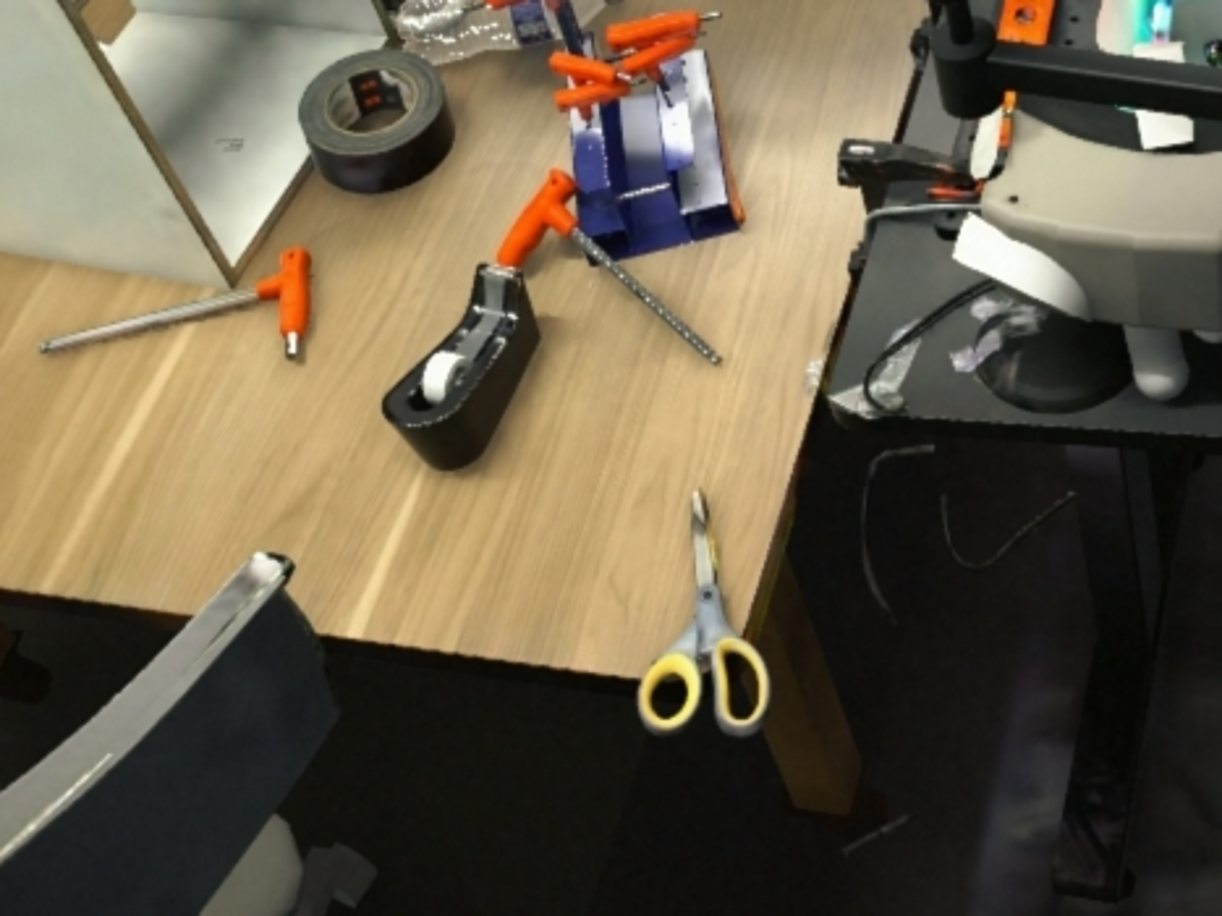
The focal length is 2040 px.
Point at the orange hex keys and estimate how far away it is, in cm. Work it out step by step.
Location: (629, 37)
Edges: (607, 43), (721, 16)
Apparent span = √((721 − 607)² + (43 − 16)²) = 117 px
True span ≈ 9.1 cm
Depth = focal length × true span ÷ apparent span = 2040 × 9.1 ÷ 117 = 158.7 cm
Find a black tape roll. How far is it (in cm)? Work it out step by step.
Location: (388, 150)
Edges: (309, 144), (446, 98)
Apparent span = √((446 − 309)² + (144 − 98)²) = 145 px
True span ≈ 12.3 cm
Depth = focal length × true span ÷ apparent span = 2040 × 12.3 ÷ 145 = 173.0 cm
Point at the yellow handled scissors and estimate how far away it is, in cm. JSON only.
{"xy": [710, 611], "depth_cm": 136.8}
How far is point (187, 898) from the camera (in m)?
1.489
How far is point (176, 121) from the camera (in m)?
1.869
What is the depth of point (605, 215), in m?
1.614
